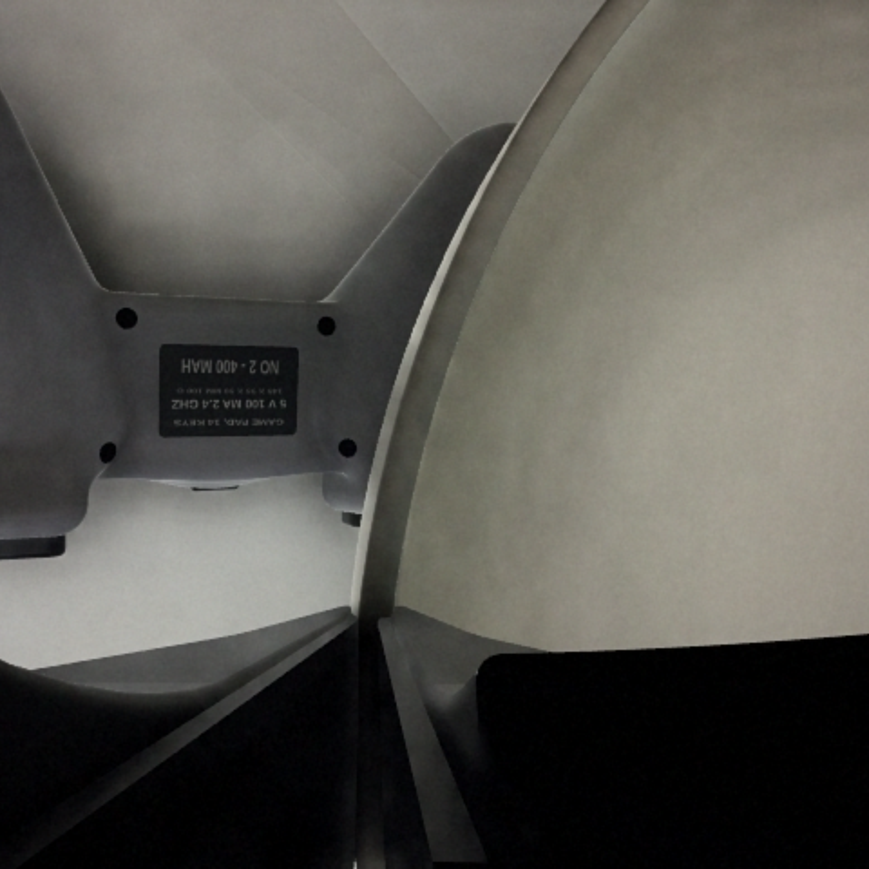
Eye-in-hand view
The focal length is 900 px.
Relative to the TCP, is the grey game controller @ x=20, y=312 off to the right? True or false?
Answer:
False.
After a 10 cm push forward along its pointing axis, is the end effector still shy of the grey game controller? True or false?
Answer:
False.
